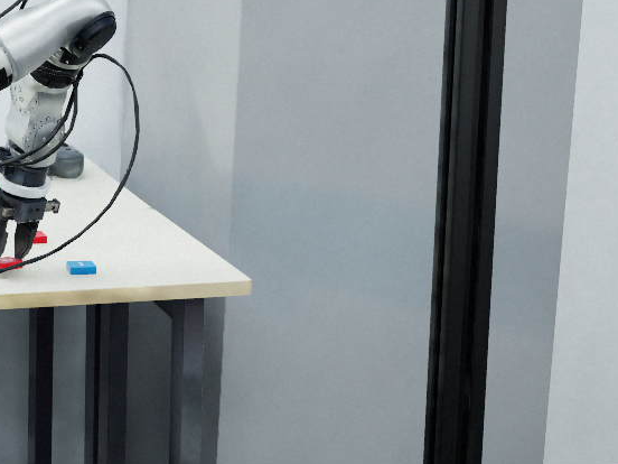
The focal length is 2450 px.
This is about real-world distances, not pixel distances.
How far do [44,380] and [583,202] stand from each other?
0.948 metres

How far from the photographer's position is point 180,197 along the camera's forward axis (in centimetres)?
343.4

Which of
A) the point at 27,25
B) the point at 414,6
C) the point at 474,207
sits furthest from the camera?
the point at 414,6

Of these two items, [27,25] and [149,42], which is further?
[149,42]

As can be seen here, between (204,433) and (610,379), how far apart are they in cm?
100.1

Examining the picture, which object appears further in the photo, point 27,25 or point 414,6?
point 414,6

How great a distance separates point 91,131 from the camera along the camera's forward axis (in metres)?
3.706

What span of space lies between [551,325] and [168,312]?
2.201ft

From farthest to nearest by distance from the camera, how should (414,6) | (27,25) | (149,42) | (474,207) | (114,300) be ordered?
1. (149,42)
2. (414,6)
3. (114,300)
4. (27,25)
5. (474,207)

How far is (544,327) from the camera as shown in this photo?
3.447m

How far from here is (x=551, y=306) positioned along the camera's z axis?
344.3cm

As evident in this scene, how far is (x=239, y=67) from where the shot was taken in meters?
3.182

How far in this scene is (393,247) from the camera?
332.7cm

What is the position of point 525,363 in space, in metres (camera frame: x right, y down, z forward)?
(0.305, 0.185, 3.449)

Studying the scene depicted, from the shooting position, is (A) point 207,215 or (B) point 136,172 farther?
(B) point 136,172

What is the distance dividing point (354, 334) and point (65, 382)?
634mm

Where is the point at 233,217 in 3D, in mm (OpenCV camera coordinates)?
(-99, -18, 3227)

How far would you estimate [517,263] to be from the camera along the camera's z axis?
340.7 centimetres

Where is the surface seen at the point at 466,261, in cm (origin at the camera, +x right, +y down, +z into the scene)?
(13.3, 2.5, 207.4)

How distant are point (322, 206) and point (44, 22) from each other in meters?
0.710

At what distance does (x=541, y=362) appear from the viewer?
345.8cm

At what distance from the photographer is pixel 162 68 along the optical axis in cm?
350.7

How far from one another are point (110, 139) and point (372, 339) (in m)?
0.609
